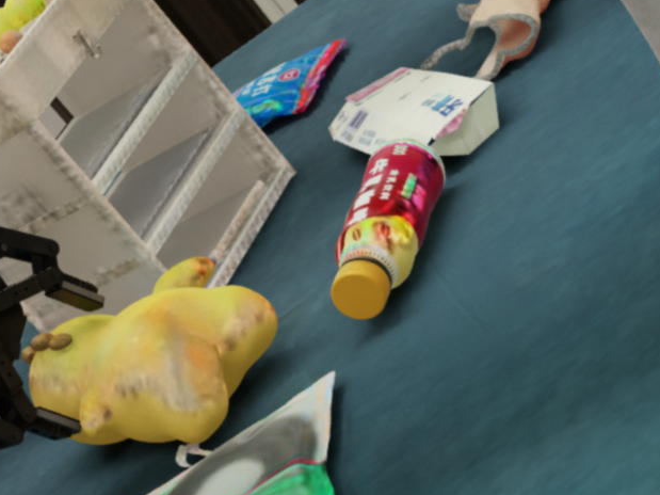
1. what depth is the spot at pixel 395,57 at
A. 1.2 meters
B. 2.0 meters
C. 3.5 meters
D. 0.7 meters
B.
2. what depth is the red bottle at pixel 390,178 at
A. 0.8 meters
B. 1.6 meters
B.
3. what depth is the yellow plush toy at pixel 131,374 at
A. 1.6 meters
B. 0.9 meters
A.
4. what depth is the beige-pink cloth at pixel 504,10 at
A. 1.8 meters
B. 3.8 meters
A.
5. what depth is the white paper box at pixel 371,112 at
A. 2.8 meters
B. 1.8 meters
B.
